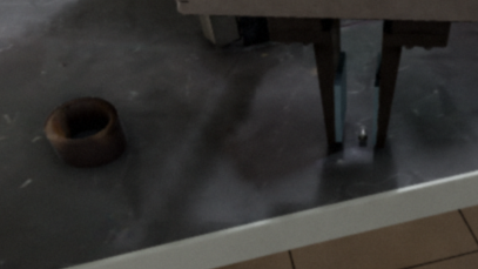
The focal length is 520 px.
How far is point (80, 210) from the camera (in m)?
0.262
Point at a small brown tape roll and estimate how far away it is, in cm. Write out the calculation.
Pixel: (98, 108)
Edge pixels: (54, 149), (119, 116)
Size in the image = √((119 − 54)² + (149 − 116)²) = 73 px
True size ≈ 3.9 cm
Distance = focal length × true size ÷ size in the image = 520 × 3.9 ÷ 73 = 27.8 cm
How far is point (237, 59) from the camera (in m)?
0.340
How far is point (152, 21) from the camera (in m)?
0.379
